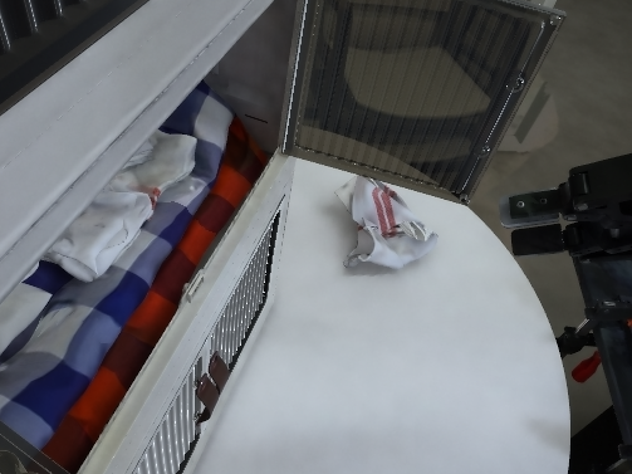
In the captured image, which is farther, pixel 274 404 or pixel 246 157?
pixel 274 404

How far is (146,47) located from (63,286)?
0.287 m

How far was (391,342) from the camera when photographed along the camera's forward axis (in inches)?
31.83

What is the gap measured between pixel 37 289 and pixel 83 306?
40mm

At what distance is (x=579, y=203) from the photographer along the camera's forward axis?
0.330 meters

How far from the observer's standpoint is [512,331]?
2.806 feet

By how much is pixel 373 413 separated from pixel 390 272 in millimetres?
241

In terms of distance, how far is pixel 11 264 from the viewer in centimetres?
18.3

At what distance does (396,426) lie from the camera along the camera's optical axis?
0.726m

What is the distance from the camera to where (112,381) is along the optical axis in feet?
1.318

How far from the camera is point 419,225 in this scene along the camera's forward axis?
2.899 feet

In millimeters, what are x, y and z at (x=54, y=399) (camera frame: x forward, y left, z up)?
(364, 167, -104)

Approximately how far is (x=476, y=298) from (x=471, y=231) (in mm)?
146

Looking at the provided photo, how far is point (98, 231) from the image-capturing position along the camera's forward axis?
1.501 feet

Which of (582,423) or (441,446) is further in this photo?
(582,423)

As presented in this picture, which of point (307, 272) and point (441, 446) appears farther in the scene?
point (307, 272)

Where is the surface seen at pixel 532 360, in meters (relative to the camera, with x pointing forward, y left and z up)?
(0.826, -0.323, -0.184)

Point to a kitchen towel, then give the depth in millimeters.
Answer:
(391, 216), 884 millimeters
